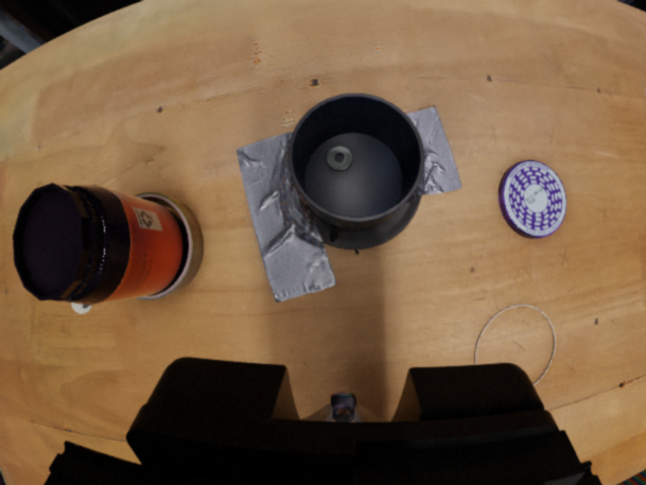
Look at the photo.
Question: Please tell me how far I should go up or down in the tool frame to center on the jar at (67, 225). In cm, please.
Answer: up: 8.4 centimeters

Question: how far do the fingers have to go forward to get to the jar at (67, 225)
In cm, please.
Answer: around 2.4 centimeters

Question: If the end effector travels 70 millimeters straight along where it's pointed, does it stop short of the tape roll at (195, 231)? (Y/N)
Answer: Y

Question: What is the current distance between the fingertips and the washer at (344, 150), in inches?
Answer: around 7.2 inches

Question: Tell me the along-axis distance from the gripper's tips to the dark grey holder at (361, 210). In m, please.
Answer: around 0.143 meters

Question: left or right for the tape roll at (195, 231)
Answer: left

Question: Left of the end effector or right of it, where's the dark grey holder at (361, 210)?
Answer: right

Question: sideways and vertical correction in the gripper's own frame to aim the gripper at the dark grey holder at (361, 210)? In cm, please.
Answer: right: 1.2 centimeters / up: 5.0 centimeters

